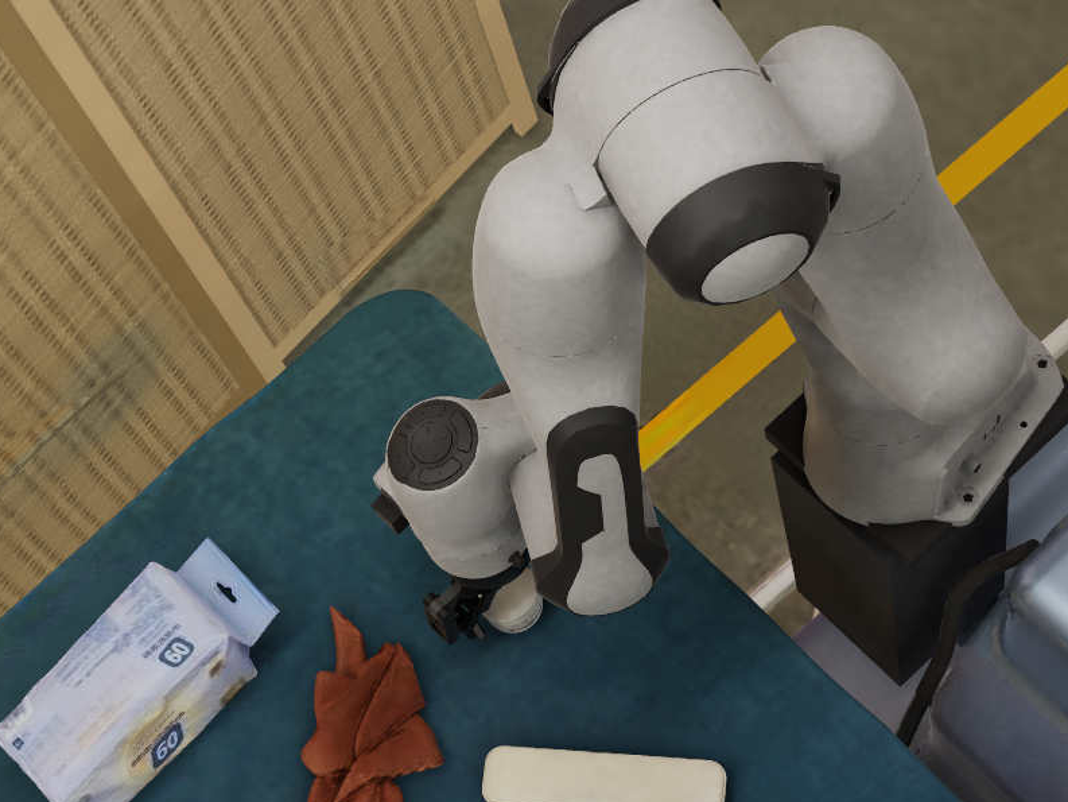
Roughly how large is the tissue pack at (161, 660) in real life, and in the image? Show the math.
True size ~ 25.0 cm
Opposite edges: (37, 785), (246, 576)
Apparent size = sqrt((246 - 37)**2 + (785 - 576)**2) = 296 px
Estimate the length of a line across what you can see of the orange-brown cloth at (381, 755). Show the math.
True size ~ 11.0 cm
Opposite edges: (308, 741), (434, 766)
Apparent size = sqrt((434 - 308)**2 + (766 - 741)**2) = 128 px
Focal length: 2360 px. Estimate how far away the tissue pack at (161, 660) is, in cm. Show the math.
Depth = focal length * true size / apparent size = 2360 * 25.0 / 296 = 199.3 cm
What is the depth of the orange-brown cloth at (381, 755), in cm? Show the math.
Depth = focal length * true size / apparent size = 2360 * 11.0 / 128 = 202.8 cm
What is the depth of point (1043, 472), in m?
2.321
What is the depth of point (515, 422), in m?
1.692
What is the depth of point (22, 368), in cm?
256.3
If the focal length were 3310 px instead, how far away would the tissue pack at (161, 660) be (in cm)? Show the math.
Depth = focal length * true size / apparent size = 3310 * 25.0 / 296 = 279.6 cm
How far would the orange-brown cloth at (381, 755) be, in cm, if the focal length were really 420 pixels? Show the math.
Depth = focal length * true size / apparent size = 420 * 11.0 / 128 = 36.1 cm
